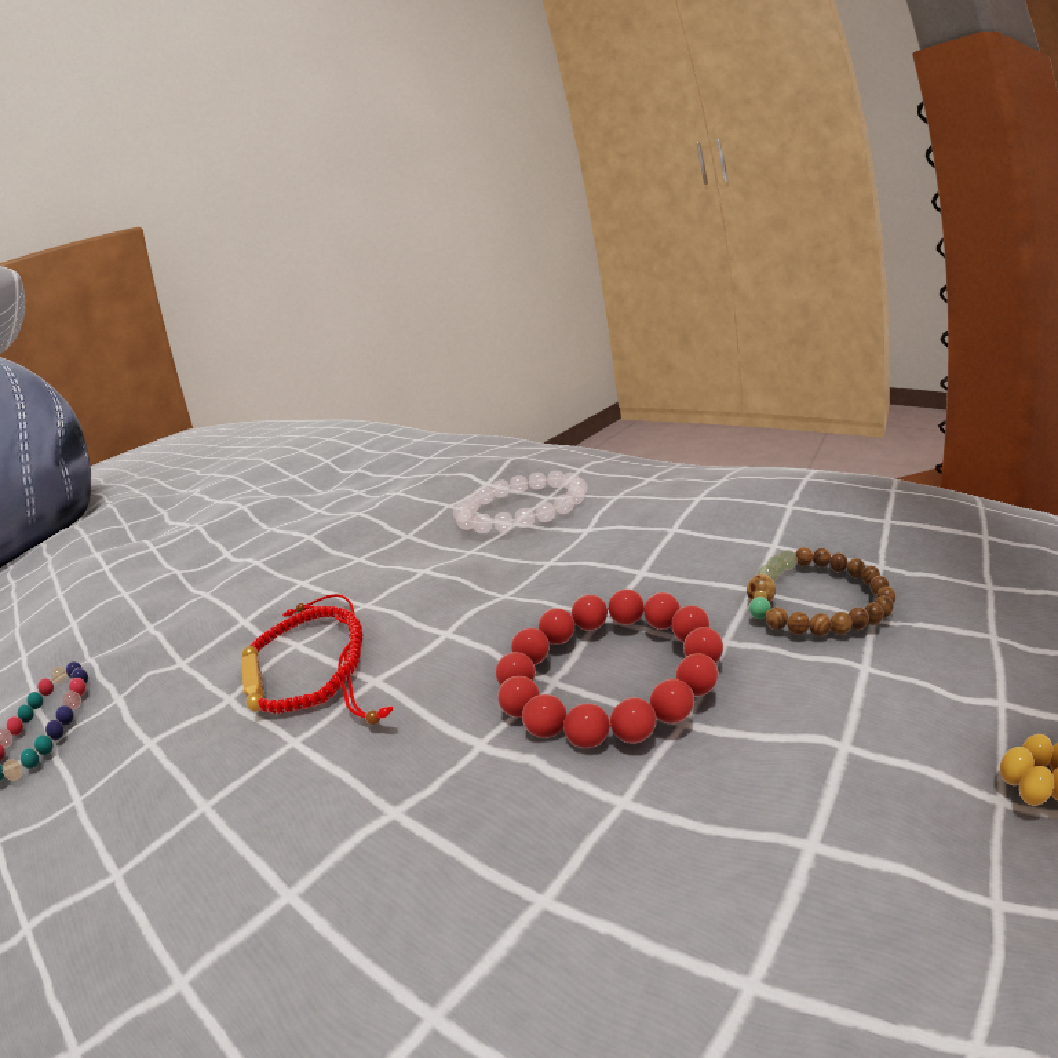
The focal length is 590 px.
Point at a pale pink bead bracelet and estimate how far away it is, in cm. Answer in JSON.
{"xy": [467, 520], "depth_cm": 32.8}
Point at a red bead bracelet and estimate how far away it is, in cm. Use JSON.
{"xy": [623, 604], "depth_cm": 20.7}
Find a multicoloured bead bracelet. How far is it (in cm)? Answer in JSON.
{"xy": [79, 689], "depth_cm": 22.1}
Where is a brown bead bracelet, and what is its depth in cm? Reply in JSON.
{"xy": [763, 588], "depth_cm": 19.9}
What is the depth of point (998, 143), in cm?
34.2
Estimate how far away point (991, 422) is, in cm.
49.1
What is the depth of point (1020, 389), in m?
0.434
